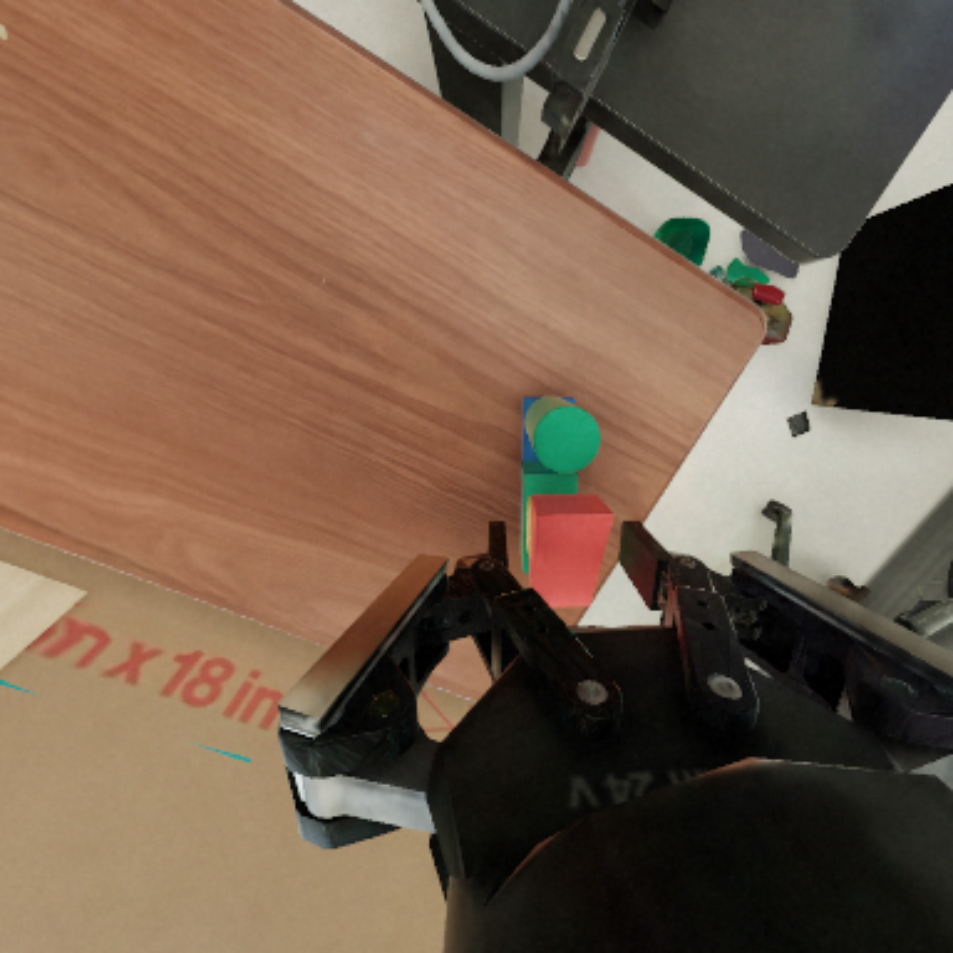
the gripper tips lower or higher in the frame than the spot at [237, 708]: higher
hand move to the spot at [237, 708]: 221 millimetres left; 163 millimetres down; 65 millimetres forward
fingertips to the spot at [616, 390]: 109 millimetres
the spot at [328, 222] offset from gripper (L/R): 118 millimetres left
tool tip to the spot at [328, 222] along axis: 78 millimetres
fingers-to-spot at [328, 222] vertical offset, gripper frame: 151 millimetres up
